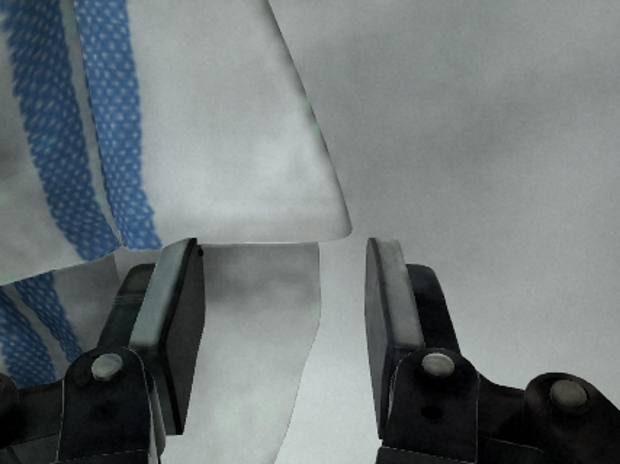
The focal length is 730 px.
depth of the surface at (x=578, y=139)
31.8 cm.
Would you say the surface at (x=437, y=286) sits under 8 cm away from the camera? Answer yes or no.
No.
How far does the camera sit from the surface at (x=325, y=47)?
33.5 cm.
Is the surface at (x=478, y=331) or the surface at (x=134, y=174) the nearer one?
The surface at (x=134, y=174).
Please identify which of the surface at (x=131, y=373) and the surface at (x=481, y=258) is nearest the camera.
The surface at (x=131, y=373).
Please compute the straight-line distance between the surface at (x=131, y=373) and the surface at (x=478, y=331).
29.8 cm.
